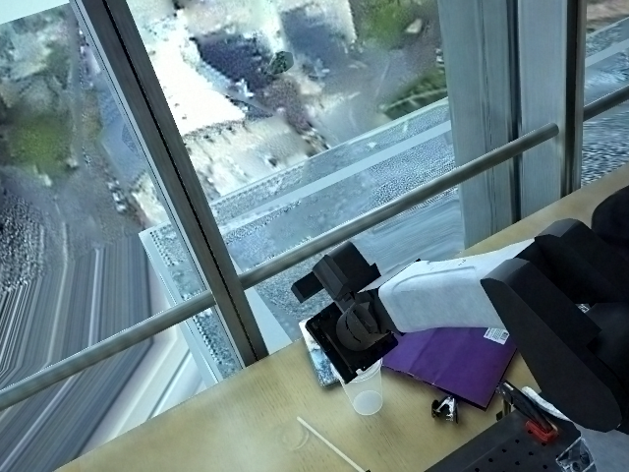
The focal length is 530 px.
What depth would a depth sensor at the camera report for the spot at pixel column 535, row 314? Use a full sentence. From the viewpoint of this photo, the spot at pixel column 535, row 314 is 351 mm away.
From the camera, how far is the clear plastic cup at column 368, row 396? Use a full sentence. The estimated depth of the clear plastic cup at column 368, row 396 from the camera is 995 mm.
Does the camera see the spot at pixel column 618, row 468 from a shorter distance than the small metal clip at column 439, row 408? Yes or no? yes
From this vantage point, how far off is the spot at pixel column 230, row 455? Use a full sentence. The depth at the spot at pixel column 230, row 455 is 1033 mm.
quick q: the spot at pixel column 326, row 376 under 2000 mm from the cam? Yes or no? yes
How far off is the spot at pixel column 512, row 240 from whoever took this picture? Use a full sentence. The camera sees the spot at pixel column 512, row 240 at a depth of 1370 mm.
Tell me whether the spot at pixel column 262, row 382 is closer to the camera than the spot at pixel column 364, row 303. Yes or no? no
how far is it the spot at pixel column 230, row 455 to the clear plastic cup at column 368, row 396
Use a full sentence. As the crow flies, the spot at pixel column 230, row 455 to the clear plastic cup at column 368, row 396 is 295 mm.
